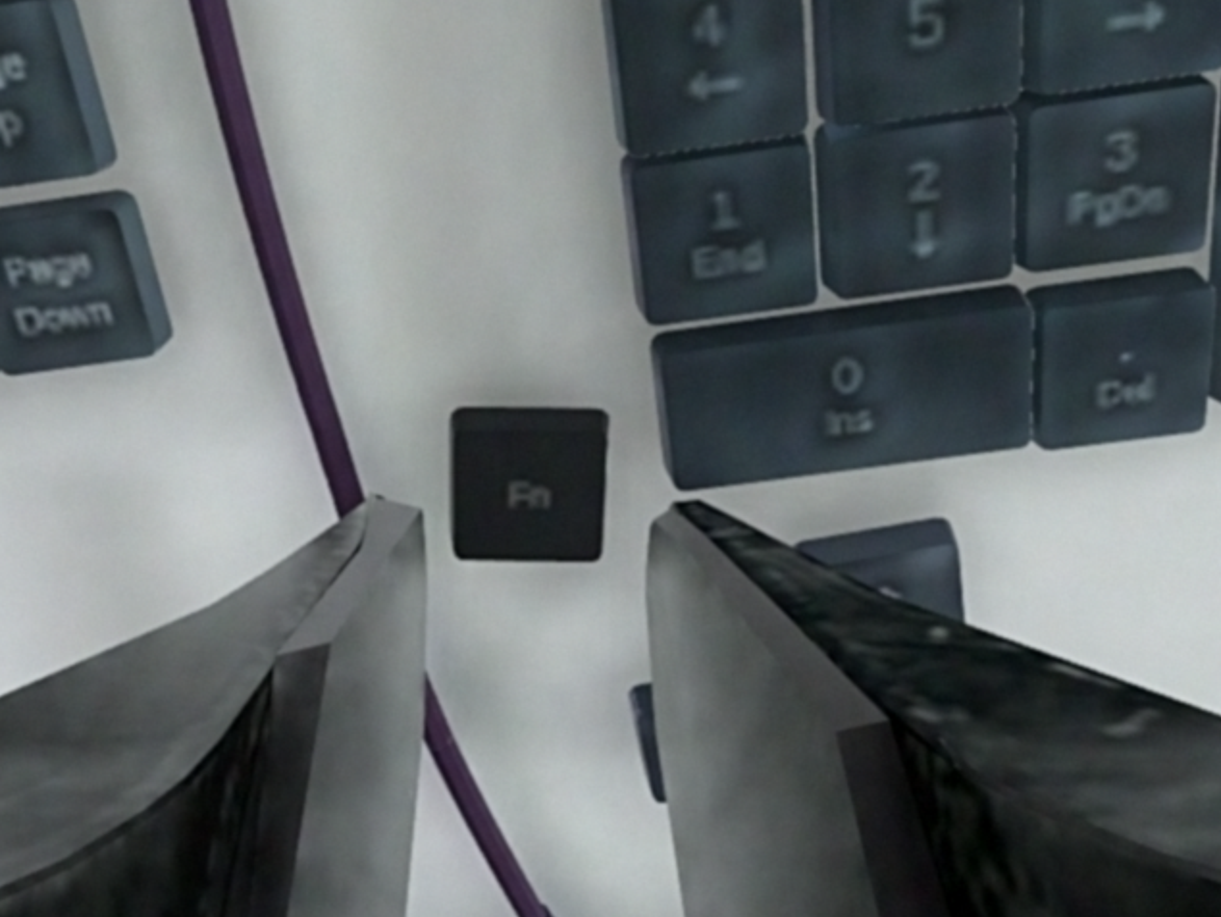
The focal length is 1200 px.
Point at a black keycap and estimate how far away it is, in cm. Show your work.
Pixel: (536, 474)
Edge pixels: (448, 484), (606, 484)
Size in the image = 606 − 448 = 158 px
Real size ≈ 1.5 cm
Distance = focal length × real size / size in the image = 1200 × 1.5 / 158 = 11.4 cm
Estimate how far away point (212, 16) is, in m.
0.103
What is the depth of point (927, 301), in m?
0.111
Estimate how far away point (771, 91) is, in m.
0.101
